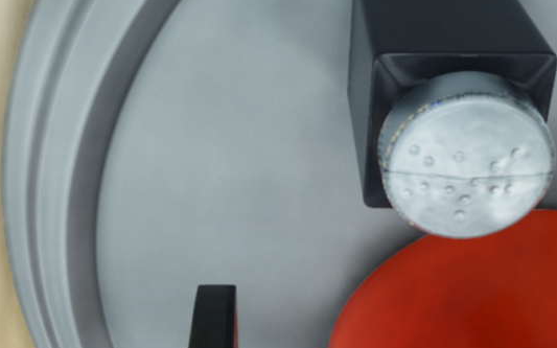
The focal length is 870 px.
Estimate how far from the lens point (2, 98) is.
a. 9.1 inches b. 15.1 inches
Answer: a.
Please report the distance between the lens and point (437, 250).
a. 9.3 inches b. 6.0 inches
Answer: a.
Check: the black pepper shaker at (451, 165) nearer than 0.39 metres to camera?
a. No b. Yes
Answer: b.
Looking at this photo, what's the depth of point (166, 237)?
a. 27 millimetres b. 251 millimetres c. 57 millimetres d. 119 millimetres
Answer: b.
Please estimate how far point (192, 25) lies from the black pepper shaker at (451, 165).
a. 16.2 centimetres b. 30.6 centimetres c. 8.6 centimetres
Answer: c.
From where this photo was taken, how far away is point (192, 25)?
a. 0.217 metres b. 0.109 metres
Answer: a.
